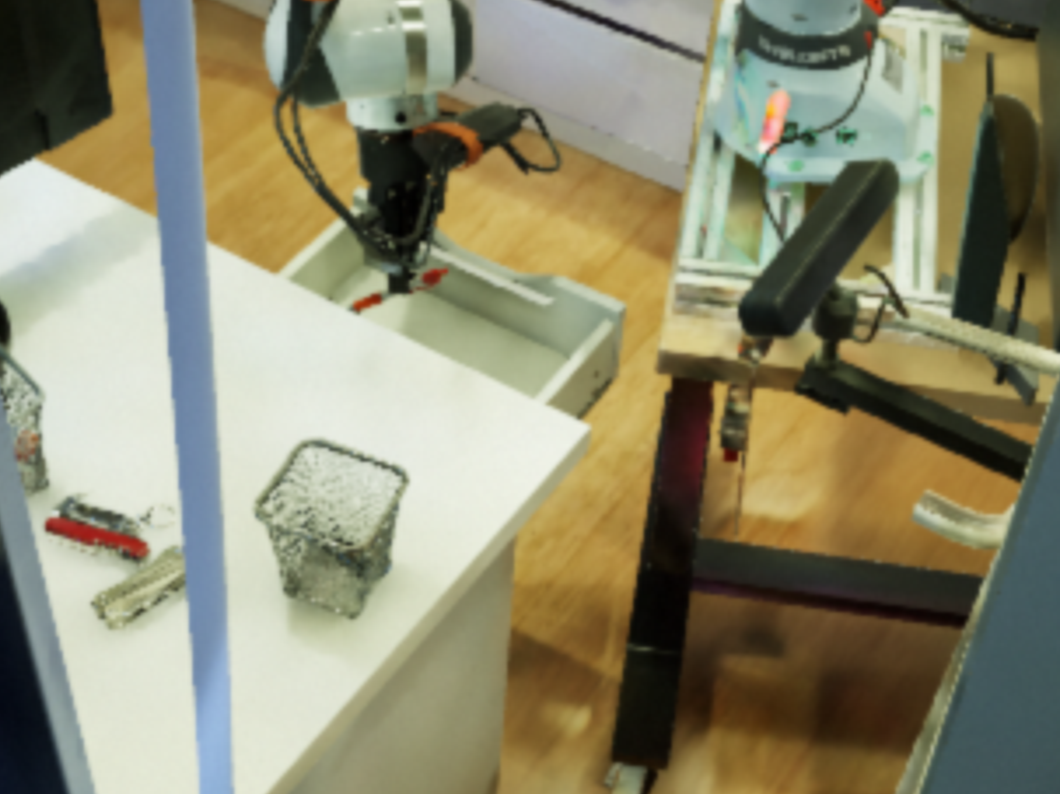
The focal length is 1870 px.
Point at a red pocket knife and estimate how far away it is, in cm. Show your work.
Position in the image: (89, 543)
Endpoints: (45, 522), (149, 557)
Size in pixels = √((149 − 45)² + (557 − 522)²) = 110 px
True size ≈ 9.3 cm
Depth = focal length × true size ÷ size in pixels = 1870 × 9.3 ÷ 110 = 158.1 cm
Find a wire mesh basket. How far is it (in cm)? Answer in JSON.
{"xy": [313, 571], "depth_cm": 147.8}
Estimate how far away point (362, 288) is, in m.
2.00
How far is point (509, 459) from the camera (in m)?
1.65
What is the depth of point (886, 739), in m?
2.39
